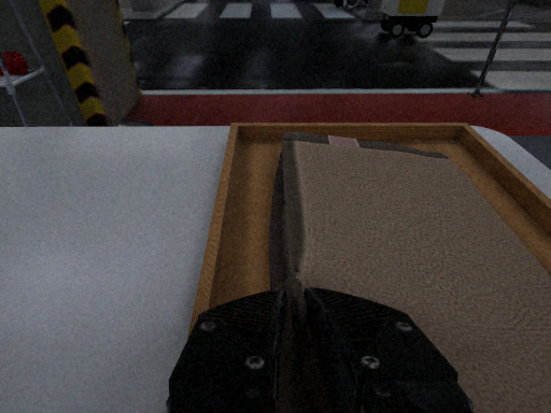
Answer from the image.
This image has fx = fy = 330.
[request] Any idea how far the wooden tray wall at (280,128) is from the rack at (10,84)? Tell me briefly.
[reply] 171.6 centimetres
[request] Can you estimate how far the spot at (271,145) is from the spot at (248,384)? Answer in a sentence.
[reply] The distance is about 29.6 centimetres.
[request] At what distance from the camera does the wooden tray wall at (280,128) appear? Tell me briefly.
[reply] Estimated at 35.2 centimetres.
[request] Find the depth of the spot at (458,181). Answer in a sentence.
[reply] I'd say 27.1 centimetres.
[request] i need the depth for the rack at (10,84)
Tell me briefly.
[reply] About 147.6 centimetres.
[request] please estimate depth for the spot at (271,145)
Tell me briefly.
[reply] About 35.1 centimetres.
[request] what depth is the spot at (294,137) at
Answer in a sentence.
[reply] It's roughly 29.7 centimetres from the lens.
